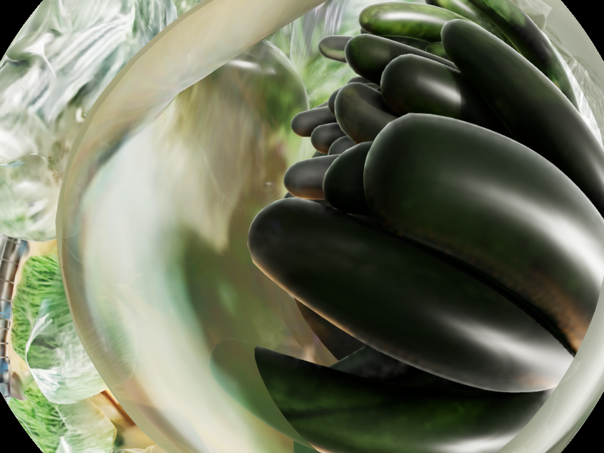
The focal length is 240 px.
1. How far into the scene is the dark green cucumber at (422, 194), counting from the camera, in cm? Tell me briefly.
It's roughly 4.0 cm from the lens.
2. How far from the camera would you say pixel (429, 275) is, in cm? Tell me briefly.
Roughly 5.6 cm.
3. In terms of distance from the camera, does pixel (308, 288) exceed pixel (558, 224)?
Yes
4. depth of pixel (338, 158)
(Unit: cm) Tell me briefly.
About 7.3 cm.
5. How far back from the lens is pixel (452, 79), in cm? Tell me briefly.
7.1 cm, roughly.
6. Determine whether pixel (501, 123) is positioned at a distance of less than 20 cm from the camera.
Yes
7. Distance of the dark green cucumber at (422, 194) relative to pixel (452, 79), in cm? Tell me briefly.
Around 7.5 cm, point to point.
